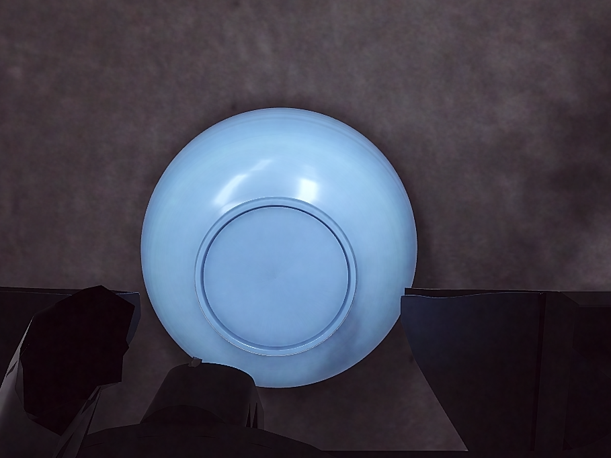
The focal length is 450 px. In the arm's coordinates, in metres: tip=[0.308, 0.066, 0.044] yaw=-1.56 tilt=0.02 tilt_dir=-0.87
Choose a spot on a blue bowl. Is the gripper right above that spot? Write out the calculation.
Blue bowl: pixel (310, 213)
Where the gripper would land: (275, 273)
Offset right in the picture ≈ 0.014 m
Offset up in the picture ≈ 0.023 m
Picture right, in the arm's axes = (cos(yaw), sin(yaw)) = (cos(-1.56), sin(-1.56)) = (0.011, -1.000)
Picture up, in the arm's axes = (-sin(yaw), cos(yaw)) = (1.000, 0.011)
Move = offset right · picture right + offset up · picture up = 0.014 · (0.011, -1.000) + 0.023 · (1.000, 0.011) = (0.023, -0.014) m
Goal = tip + move = (0.308, 0.066) + (0.023, -0.014) = (0.331, 0.052) m
Length of the move = √(0.023² + (-0.014)²) = 0.027 m
Lined up (within 0.02 m)? 0.027 ≥ 0.02, so no
